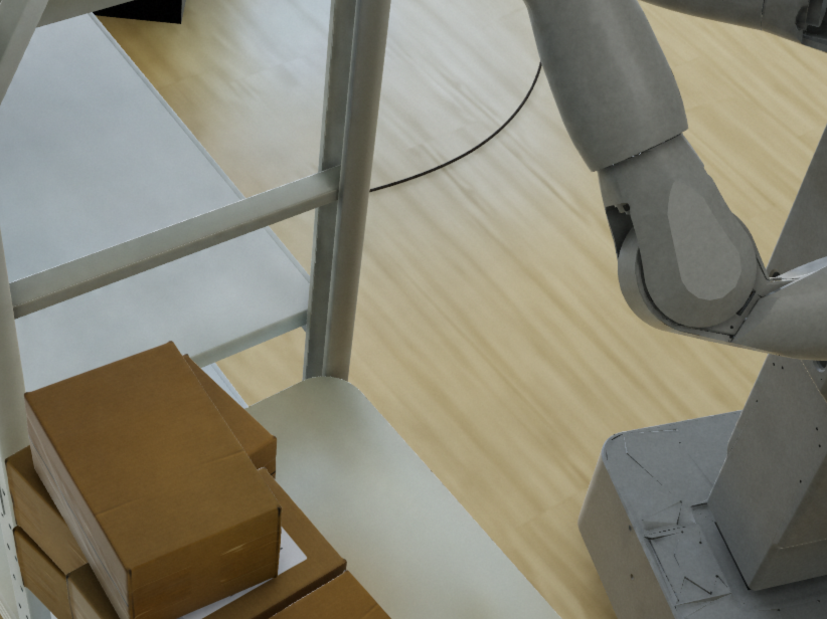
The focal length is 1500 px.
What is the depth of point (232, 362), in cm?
258.5
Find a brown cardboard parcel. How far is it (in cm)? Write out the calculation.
Location: (153, 477)
Edges: (90, 369), (221, 599)
Size in the image = √((221 − 90)² + (599 − 369)²) = 265 px
True size ≈ 21.6 cm
Depth = focal length × true size ÷ size in the image = 1500 × 21.6 ÷ 265 = 122.3 cm
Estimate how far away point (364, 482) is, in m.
1.568
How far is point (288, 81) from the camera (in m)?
3.043
